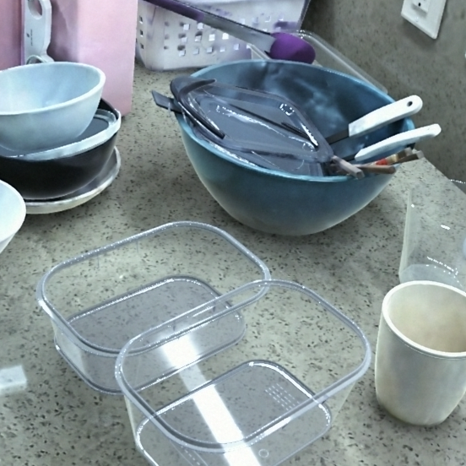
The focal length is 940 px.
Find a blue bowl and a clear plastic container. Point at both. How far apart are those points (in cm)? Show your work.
Blue bowl: at (235, 190), depth: about 92.3 cm
Clear plastic container: at (226, 398), depth: about 77.8 cm
Gap in the image plane: about 16.8 cm
Depth gap = 92.3 - 77.8 = 14.5 cm
Distance = sqrt(gap in the image plane^2 + depth gap^2) = sqrt(16.8^2 + 14.5^2) = 22.2 cm
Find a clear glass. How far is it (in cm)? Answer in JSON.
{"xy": [461, 222], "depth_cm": 94.5}
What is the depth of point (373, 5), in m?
1.227
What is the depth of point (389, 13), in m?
1.197
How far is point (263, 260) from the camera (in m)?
0.949
